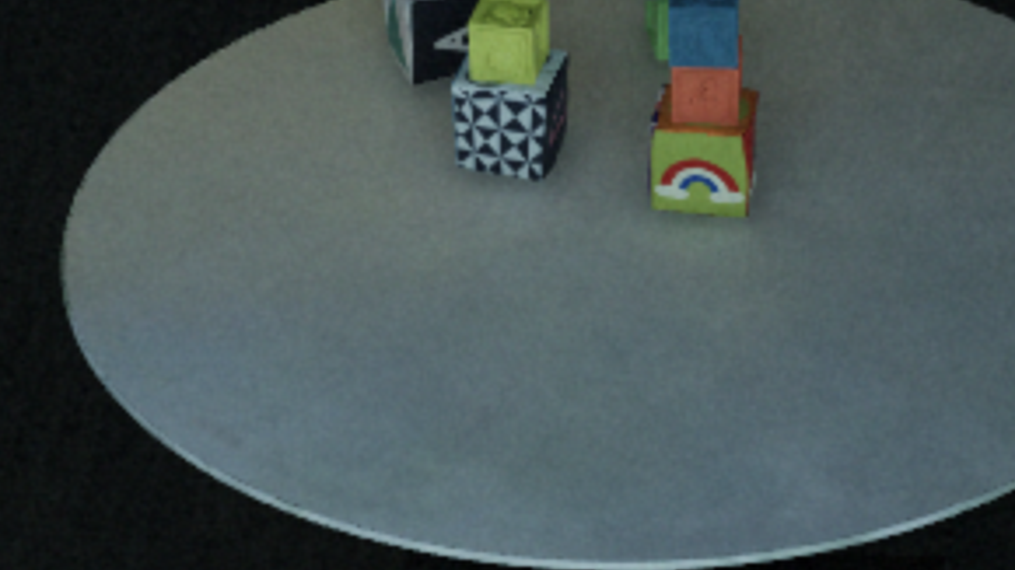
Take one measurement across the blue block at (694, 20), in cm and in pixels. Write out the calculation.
Actual size ≈ 5.4 cm
Edges: (668, 20), (737, 20)
Size in the image = 737 − 668 = 69 px
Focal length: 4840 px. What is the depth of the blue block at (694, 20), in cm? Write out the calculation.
Distance from the camera = focal length × actual size / size in the image = 4840 × 5.4 / 69 = 378.8 cm
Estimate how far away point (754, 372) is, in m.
3.696
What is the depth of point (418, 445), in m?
3.635
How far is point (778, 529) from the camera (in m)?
3.520
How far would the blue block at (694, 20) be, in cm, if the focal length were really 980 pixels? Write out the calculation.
Distance from the camera = focal length × actual size / size in the image = 980 × 5.4 / 69 = 76.7 cm
